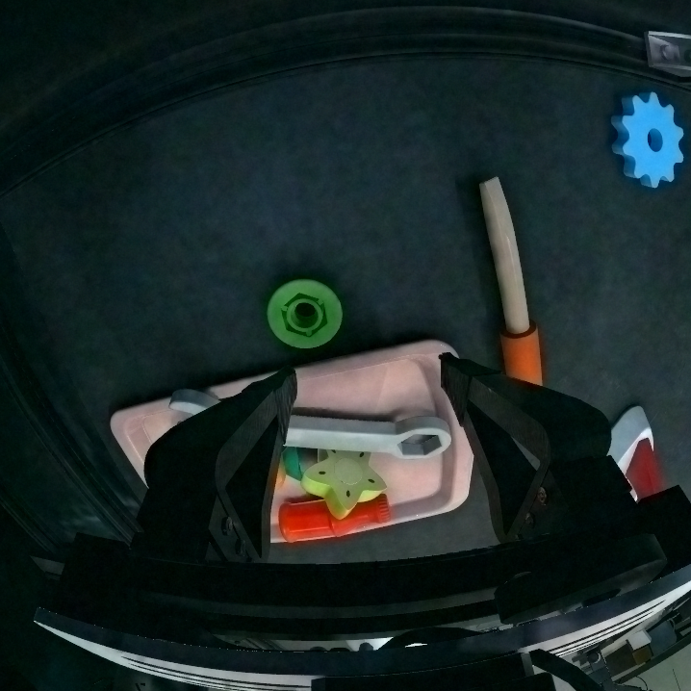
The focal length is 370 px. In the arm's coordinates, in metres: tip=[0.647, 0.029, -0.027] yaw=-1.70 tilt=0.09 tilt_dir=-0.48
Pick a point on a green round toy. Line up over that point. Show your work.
Green round toy: pixel (288, 325)
Where the gripper would land: (361, 325)
Offset right in the image: about -0.035 m
Offset up in the image: about 0.008 m
Image right, in the arm's axes = (cos(yaw), sin(yaw)) = (cos(-1.70), sin(-1.70)) = (-0.129, -0.992)
Image up, in the arm's axes = (-sin(yaw), cos(yaw)) = (0.992, -0.129)
Move = offset right * image right + offset up * image up = -0.035 * (-0.129, -0.992) + 0.008 * (0.992, -0.129) = (0.012, 0.034) m
New position = tip + move = (0.647, 0.029) + (0.012, 0.034) = (0.659, 0.063) m
Length of the move = sqrt(0.012^2 + 0.034^2) = 0.036 m
Lined up before moving (within 0.02 m)? 0.036 >= 0.02, so no
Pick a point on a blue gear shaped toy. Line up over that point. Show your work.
Blue gear shaped toy: pixel (651, 158)
Where the gripper would land: (361, 325)
Offset right in the image: about 0.155 m
Offset up in the image: about 0.099 m
Image right, in the arm's axes = (cos(yaw), sin(yaw)) = (cos(-1.70), sin(-1.70)) = (-0.129, -0.992)
Image up, in the arm's axes = (-sin(yaw), cos(yaw)) = (0.992, -0.129)
Move = offset right * image right + offset up * image up = 0.155 * (-0.129, -0.992) + 0.099 * (0.992, -0.129) = (0.078, -0.167) m
New position = tip + move = (0.647, 0.029) + (0.078, -0.167) = (0.725, -0.138) m
Length of the move = sqrt(0.078^2 + (-0.167)^2) = 0.184 m
Lined up before moving (within 0.02 m)? 0.184 >= 0.02, so no
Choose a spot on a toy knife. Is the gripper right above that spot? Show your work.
Toy knife: pixel (524, 338)
Where the gripper would land: (361, 325)
Offset right in the image: about 0.080 m
Offset up in the image: about -0.001 m
Image right, in the arm's axes = (cos(yaw), sin(yaw)) = (cos(-1.70), sin(-1.70)) = (-0.129, -0.992)
Image up, in the arm's axes = (-sin(yaw), cos(yaw)) = (0.992, -0.129)
Move = offset right * image right + offset up * image up = 0.080 * (-0.129, -0.992) + (-0.001) * (0.992, -0.129) = (-0.011, -0.079) m
New position = tip + move = (0.647, 0.029) + (-0.011, -0.079) = (0.636, -0.050) m
Length of the move = sqrt((-0.011)^2 + (-0.079)^2) = 0.080 m
Lined up (within 0.02 m)? 0.080 >= 0.02, so no
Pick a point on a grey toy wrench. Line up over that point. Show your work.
Grey toy wrench: pixel (348, 438)
Where the gripper would land: (361, 325)
Offset right in the image: about -0.010 m
Offset up in the image: about -0.058 m
Image right, in the arm's axes = (cos(yaw), sin(yaw)) = (cos(-1.70), sin(-1.70)) = (-0.129, -0.992)
Image up, in the arm's axes = (-sin(yaw), cos(yaw)) = (0.992, -0.129)
Move = offset right * image right + offset up * image up = -0.010 * (-0.129, -0.992) + (-0.058) * (0.992, -0.129) = (-0.056, 0.017) m
New position = tip + move = (0.647, 0.029) + (-0.056, 0.017) = (0.591, 0.046) m
Length of the move = sqrt((-0.056)^2 + 0.017^2) = 0.059 m
Lined up before moving (within 0.02 m)? 0.059 >= 0.02, so no
